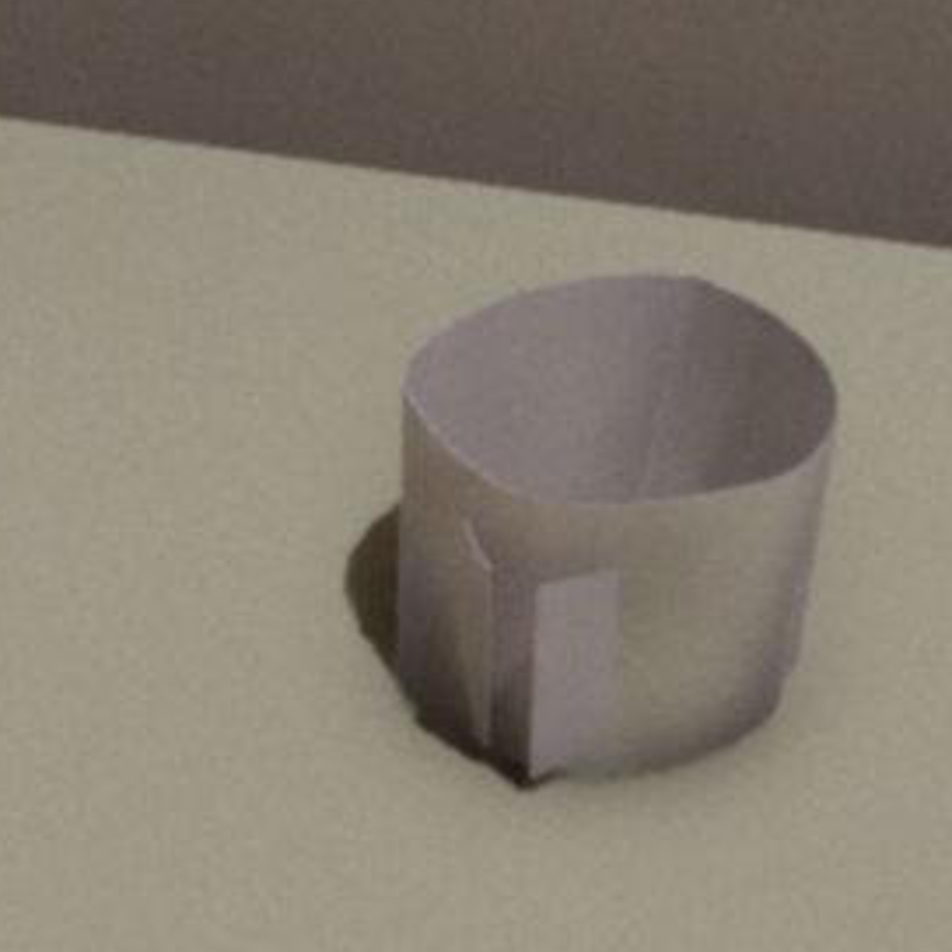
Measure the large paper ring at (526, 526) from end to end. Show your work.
Actual span ≈ 4.8 cm
Edges: (399, 521), (818, 532)
Span in pixels = √((818 − 399)² + (532 − 521)²) = 419 px
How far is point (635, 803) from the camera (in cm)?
15.4
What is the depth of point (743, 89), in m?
0.319
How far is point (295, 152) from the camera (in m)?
0.338
